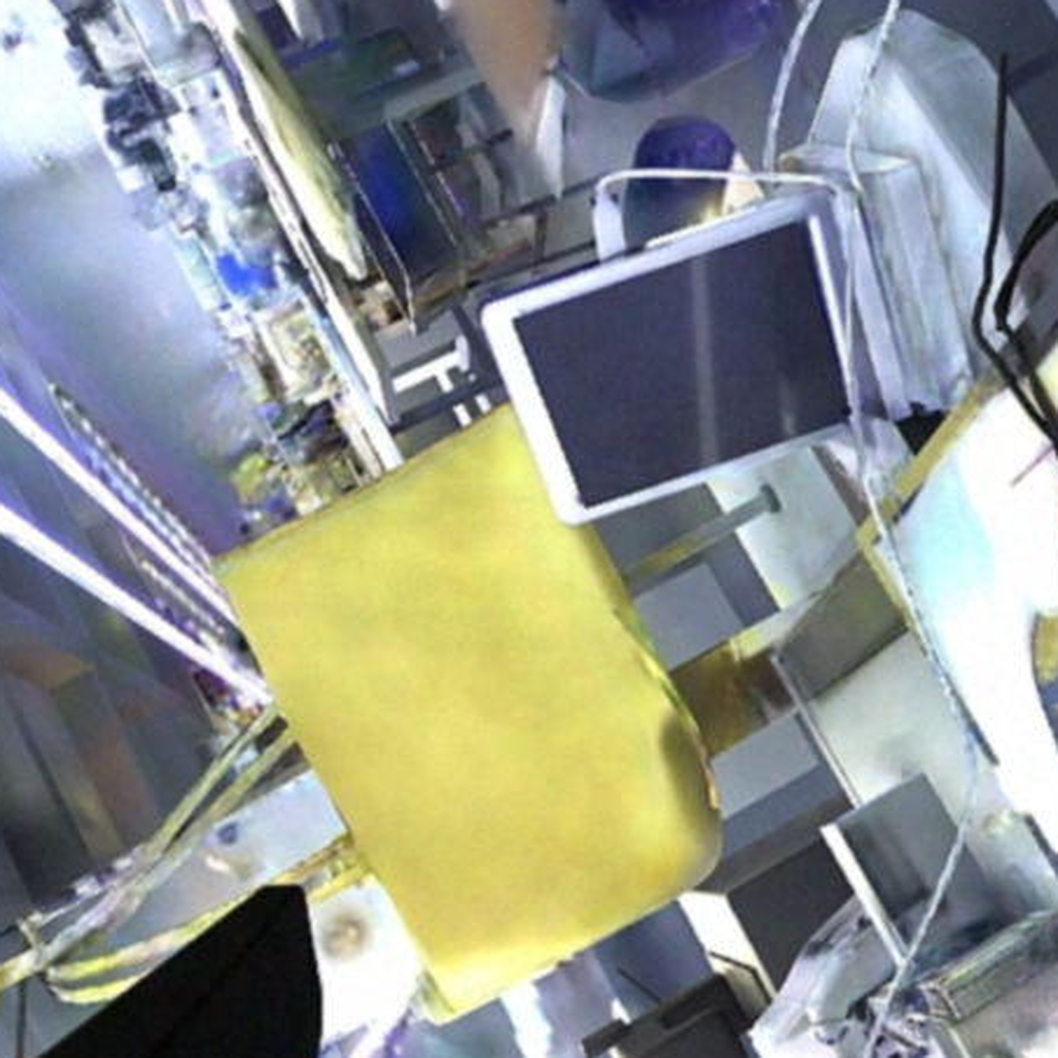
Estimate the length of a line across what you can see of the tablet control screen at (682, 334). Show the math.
Real span ~ 15.2 cm
Edges: (650, 240), (730, 473)
Apparent span = sqrt((730 - 650)**2 + (473 - 240)**2) = 246 px
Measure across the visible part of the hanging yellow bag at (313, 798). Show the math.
Real span ~ 52.4 cm
Edges: (49, 941), (641, 622)
Apparent span = sqrt((641 - 49)**2 + (941 - 622)**2) = 672 px
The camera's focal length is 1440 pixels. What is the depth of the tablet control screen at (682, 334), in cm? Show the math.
Distance from the camera = focal length * real span / apparent span = 1440 * 15.2 / 246 = 89.0 cm
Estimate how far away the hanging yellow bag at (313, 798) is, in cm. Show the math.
Distance from the camera = focal length * real span / apparent span = 1440 * 52.4 / 672 = 112.3 cm
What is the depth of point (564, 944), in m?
1.065
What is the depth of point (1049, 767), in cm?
67.3
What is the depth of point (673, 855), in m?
1.040
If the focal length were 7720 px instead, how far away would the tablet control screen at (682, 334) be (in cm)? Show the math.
Distance from the camera = focal length * real span / apparent span = 7720 * 15.2 / 246 = 477.0 cm
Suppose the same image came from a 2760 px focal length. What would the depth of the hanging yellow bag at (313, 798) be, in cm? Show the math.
Distance from the camera = focal length * real span / apparent span = 2760 * 52.4 / 672 = 215.2 cm
